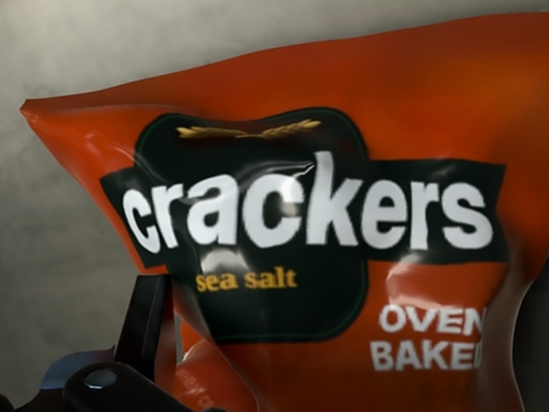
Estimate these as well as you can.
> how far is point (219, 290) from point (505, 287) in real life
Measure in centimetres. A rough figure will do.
Estimated: 6 centimetres.
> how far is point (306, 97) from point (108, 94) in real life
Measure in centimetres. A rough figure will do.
Estimated: 5 centimetres.
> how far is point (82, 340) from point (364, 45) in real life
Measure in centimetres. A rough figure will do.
Estimated: 14 centimetres.
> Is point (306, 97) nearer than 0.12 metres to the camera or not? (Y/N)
N
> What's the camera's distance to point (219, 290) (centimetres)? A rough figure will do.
That's 14 centimetres.
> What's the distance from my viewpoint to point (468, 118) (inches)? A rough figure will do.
Roughly 6 inches.
